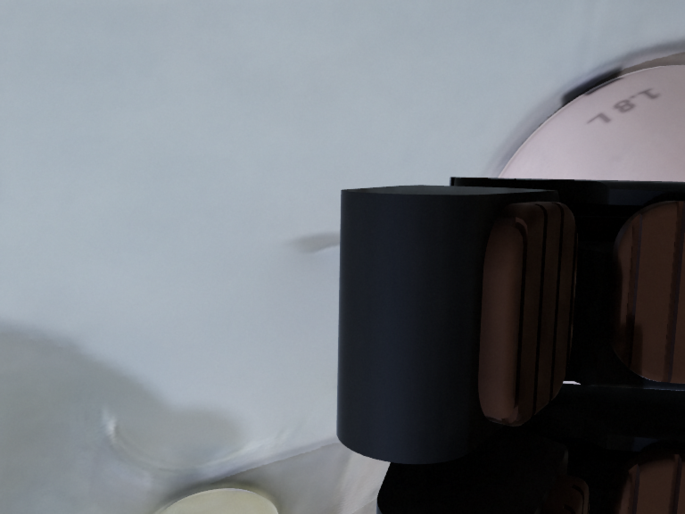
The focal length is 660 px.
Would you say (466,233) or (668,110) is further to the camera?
(668,110)

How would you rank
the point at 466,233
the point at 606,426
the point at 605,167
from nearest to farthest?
the point at 466,233, the point at 606,426, the point at 605,167

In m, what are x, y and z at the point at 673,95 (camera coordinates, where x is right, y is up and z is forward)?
(0.123, 0.060, 0.246)

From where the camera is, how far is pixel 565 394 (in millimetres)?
76

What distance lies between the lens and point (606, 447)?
0.217 ft

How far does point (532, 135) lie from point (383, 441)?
0.800 feet

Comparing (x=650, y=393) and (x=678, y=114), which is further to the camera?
(x=678, y=114)

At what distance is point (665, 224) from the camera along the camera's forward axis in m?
0.062

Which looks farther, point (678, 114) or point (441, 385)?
point (678, 114)

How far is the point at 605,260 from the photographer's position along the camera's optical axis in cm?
6.6

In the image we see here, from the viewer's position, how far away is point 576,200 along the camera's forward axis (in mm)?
68

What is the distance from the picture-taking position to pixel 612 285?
0.065 m

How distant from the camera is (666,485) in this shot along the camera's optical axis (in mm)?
64

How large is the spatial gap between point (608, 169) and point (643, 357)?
189 mm

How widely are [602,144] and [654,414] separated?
193 millimetres

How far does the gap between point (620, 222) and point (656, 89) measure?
21.0cm

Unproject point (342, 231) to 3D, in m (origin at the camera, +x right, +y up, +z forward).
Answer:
(0.000, 0.002, 0.050)

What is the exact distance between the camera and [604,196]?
2.58 inches

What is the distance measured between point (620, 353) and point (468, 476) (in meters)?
0.021

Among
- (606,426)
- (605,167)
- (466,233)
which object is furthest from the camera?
(605,167)

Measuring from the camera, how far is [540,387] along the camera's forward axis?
0.055 m

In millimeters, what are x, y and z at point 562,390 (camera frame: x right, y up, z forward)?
(26, -16, 77)
